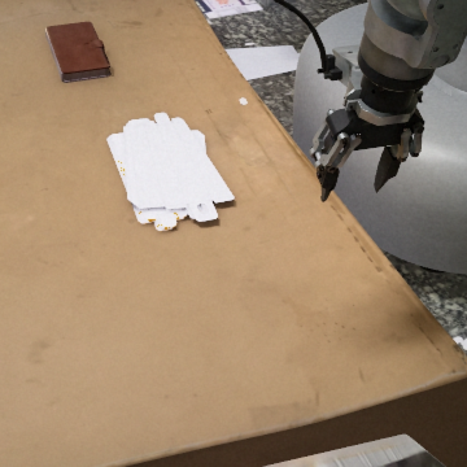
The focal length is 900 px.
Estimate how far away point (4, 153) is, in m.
1.328
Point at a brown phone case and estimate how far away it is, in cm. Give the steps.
Location: (78, 61)
Edge pixels: (51, 55), (104, 48)
Size in pixels = sqrt((104 - 51)^2 + (55 - 48)^2) = 53 px
Physical size ≈ 9.1 cm
Distance from the camera = focal length * physical size / size in pixels = 900 * 9.1 / 53 = 154.5 cm
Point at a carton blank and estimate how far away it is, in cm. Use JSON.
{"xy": [180, 162], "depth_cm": 129.6}
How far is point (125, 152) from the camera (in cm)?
131.9
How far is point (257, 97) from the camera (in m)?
1.434
